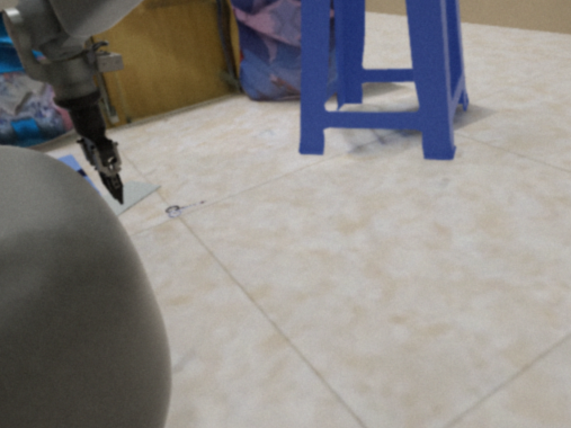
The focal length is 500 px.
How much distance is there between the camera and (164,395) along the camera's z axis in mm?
456

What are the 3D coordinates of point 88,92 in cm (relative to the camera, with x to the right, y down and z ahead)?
(-30.5, -18.8, 78.6)

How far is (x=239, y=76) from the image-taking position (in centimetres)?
148.7

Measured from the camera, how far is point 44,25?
0.709m

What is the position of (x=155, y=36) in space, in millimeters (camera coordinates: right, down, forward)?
(-356, -489, 1386)

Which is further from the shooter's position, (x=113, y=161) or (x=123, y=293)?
(x=113, y=161)

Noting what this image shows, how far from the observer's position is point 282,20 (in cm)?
127.0

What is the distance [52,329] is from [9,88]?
1.108 meters

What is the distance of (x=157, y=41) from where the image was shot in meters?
1.392

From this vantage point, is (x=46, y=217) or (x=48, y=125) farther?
(x=48, y=125)

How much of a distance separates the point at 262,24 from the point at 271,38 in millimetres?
44

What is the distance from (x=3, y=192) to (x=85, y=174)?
0.701m

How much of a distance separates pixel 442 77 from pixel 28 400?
81.5 centimetres

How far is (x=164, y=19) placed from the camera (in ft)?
4.533

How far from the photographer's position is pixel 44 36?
71.5 cm

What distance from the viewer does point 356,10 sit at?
1156 millimetres
